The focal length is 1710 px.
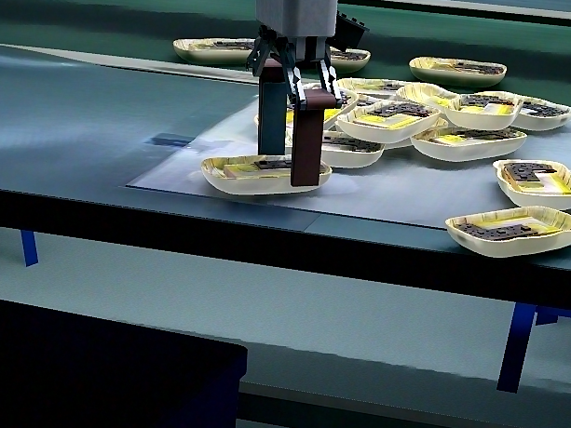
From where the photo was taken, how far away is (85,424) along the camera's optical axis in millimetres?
2335

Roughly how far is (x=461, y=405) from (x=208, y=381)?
82.2cm

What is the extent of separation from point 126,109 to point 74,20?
1.493 ft

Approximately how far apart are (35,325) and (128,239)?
1108mm

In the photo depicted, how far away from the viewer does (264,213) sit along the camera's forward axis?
49.16 inches

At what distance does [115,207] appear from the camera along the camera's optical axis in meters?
1.247

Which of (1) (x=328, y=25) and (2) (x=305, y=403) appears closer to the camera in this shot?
(1) (x=328, y=25)

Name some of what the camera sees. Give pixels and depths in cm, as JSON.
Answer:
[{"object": "cream open casing", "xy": [450, 74], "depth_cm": 170.4}, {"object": "cream rounded tray", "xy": [365, 127], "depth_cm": 135.6}]

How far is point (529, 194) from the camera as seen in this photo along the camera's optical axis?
4.136ft

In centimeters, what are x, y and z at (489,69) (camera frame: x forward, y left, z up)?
(172.6, -20.6, 14.6)

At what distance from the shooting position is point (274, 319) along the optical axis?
10.402 feet

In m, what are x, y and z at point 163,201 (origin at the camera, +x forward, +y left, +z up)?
(1.266, 0.090, 0.009)

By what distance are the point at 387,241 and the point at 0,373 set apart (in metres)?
1.272

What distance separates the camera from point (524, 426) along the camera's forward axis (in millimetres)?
2760

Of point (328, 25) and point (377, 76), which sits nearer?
point (328, 25)

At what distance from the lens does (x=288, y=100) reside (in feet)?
4.855

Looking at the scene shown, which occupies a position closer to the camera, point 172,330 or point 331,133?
point 331,133

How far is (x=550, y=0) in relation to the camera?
2.179 meters
